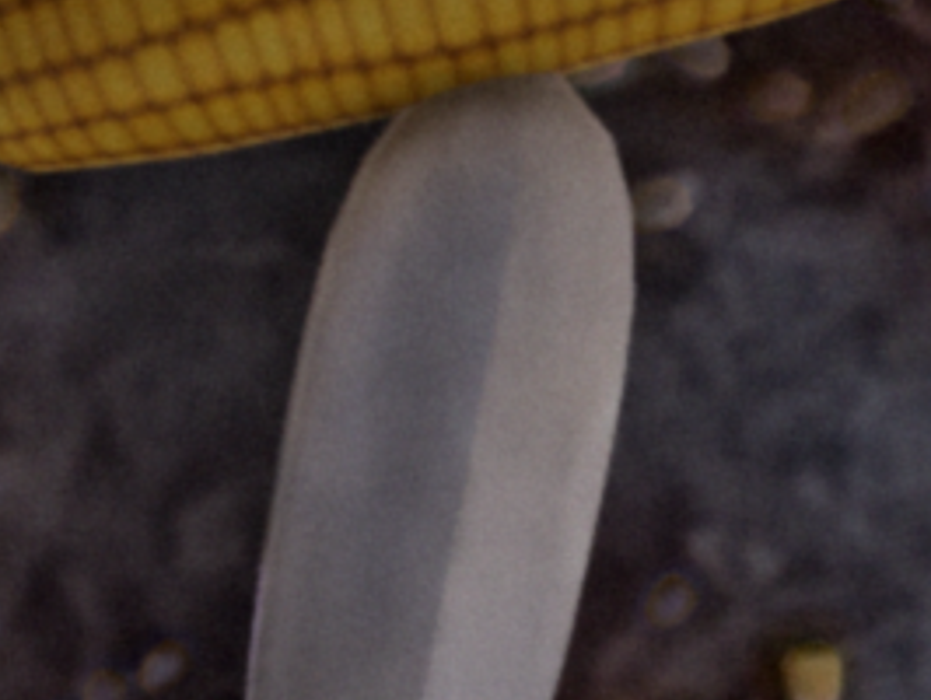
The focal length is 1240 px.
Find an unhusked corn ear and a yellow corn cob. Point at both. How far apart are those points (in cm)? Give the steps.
Unhusked corn ear: pixel (460, 628), depth ≈ 15.1 cm
Yellow corn cob: pixel (36, 43), depth ≈ 15.1 cm
Offset across the image ≈ 8.8 cm
Depth offset = 15.1 − 15.1 = 0.0 cm
Straight-line distance = √(offset across the image² + depth offset²) = √(8.8² + 0.0²) = 8.8 cm
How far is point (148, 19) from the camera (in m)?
0.148
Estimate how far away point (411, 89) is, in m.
0.157
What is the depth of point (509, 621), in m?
0.153
